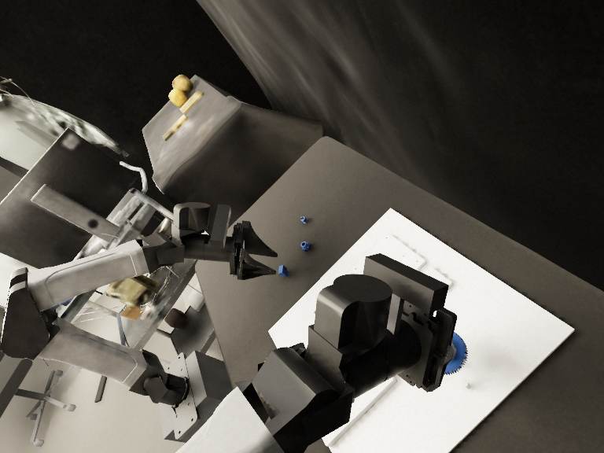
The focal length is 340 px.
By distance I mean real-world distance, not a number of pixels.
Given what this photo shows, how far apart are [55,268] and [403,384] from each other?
0.623 meters

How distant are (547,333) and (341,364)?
343 mm

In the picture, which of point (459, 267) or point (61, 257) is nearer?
point (459, 267)

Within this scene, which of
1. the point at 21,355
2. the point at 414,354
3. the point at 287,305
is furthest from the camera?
the point at 287,305

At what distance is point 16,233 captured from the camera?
1.329m

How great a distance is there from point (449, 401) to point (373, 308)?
298mm

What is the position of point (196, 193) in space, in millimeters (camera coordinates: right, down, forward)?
(-559, -177, 1814)

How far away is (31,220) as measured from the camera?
1348 mm

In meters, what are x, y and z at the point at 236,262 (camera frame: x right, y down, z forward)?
(-0.149, 0.081, 0.777)

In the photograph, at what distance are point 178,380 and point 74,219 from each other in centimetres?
93.2

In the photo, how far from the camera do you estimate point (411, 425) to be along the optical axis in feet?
1.658

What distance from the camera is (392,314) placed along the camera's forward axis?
0.371m

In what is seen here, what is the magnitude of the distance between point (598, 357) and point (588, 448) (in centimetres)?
10.8

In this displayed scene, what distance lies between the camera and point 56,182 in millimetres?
1373

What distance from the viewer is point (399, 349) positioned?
0.364 m

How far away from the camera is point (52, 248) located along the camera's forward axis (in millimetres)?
1412

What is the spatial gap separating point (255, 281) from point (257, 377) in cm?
57.8

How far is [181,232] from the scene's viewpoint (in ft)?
2.287

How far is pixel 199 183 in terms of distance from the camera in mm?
1796

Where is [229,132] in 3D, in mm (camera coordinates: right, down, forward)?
(-371, -479, 1749)

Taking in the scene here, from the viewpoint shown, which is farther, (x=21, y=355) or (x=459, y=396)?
(x=21, y=355)

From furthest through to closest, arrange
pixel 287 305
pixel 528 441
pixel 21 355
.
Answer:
1. pixel 287 305
2. pixel 21 355
3. pixel 528 441

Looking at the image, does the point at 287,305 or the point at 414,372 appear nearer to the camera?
the point at 414,372
